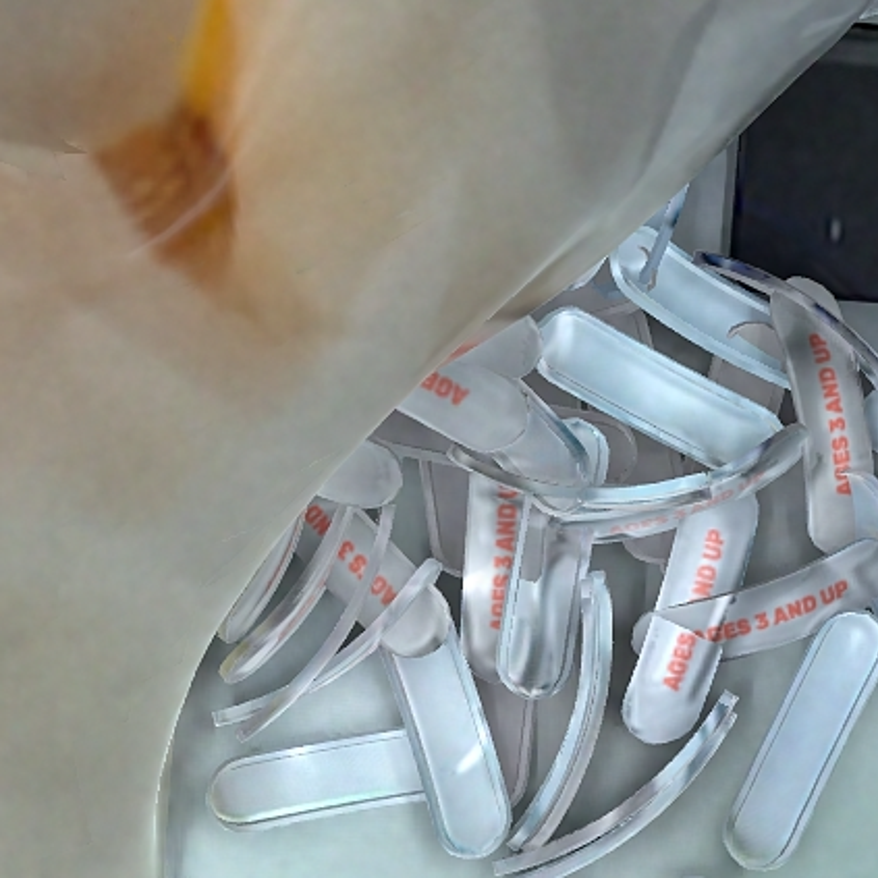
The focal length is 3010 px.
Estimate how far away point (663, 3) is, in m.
0.66
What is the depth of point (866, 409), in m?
0.81
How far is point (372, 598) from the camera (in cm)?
78.8
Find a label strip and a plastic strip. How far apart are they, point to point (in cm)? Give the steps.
Label strip: pixel (793, 752), depth ~ 80.2 cm
Plastic strip: pixel (279, 771), depth ~ 79.6 cm
Difference in the image plane ~ 13.6 cm
Depth difference = 80.2 - 79.6 = 0.6 cm
Total distance = sqrt(difference in the image plane**2 + depth difference**2) = sqrt(13.6**2 + 0.6**2) = 13.6 cm
